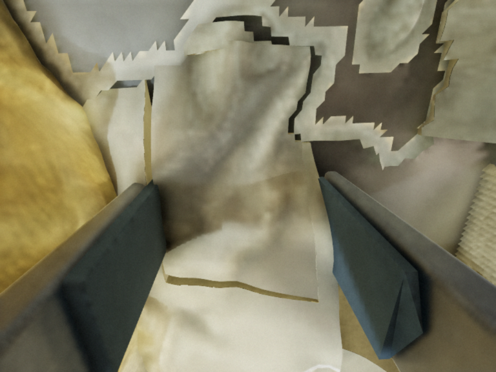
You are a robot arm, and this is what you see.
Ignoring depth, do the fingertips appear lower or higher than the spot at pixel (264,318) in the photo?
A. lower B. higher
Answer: B
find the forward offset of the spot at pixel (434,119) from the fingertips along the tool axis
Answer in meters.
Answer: 0.007 meters
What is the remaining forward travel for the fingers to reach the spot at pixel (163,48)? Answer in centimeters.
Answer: 1.0 centimeters
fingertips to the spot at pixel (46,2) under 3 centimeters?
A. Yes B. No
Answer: B
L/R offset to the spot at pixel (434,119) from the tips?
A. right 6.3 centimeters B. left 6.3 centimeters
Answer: A
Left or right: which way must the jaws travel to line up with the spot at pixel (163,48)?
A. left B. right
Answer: A
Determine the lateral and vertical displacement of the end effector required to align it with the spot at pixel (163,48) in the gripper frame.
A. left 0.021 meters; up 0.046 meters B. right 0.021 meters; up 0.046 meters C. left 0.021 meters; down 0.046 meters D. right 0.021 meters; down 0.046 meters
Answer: A
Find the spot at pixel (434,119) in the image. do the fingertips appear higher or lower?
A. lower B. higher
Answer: A
